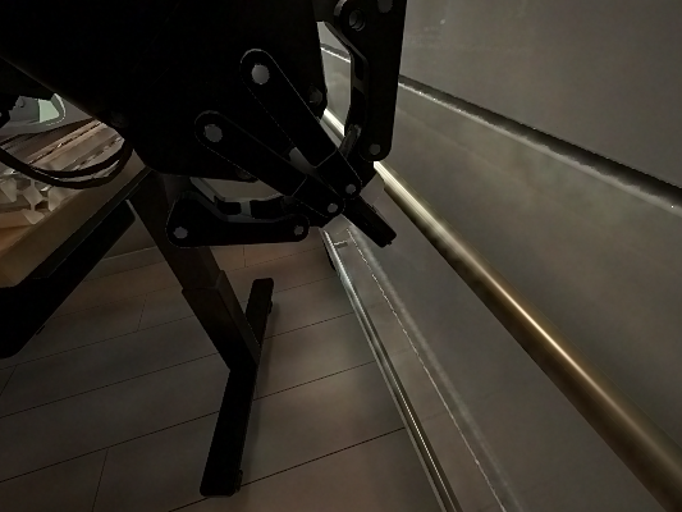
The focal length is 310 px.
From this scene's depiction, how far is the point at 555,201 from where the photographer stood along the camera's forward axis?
113 mm

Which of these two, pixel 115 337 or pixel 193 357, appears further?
pixel 115 337

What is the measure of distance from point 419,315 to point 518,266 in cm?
15.0

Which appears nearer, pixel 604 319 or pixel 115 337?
pixel 604 319

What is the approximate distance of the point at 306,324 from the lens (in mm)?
1069

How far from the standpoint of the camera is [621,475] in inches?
4.70

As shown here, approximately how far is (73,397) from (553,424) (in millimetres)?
1267

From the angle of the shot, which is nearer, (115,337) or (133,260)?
(115,337)

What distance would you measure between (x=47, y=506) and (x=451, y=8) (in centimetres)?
119.2

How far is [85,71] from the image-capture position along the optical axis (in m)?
0.07

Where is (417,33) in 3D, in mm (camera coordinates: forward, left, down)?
(169, -41, -119)

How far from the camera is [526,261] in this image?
0.444ft

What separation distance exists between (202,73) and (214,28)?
0.043ft

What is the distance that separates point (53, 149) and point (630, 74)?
17.83 inches

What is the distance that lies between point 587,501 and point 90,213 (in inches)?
17.56

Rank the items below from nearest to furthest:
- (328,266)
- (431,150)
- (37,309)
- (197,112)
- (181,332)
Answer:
(197,112), (431,150), (37,309), (181,332), (328,266)

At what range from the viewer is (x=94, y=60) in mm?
73

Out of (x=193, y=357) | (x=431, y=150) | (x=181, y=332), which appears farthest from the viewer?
(x=181, y=332)

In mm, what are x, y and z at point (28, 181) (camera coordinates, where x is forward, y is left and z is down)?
(272, 279, -67)

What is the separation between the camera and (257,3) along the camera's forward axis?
93 mm

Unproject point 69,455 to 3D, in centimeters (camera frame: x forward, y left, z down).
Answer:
(81.4, 72.6, 53.2)

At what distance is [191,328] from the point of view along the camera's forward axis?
3.614 ft

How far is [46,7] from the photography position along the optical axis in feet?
0.21
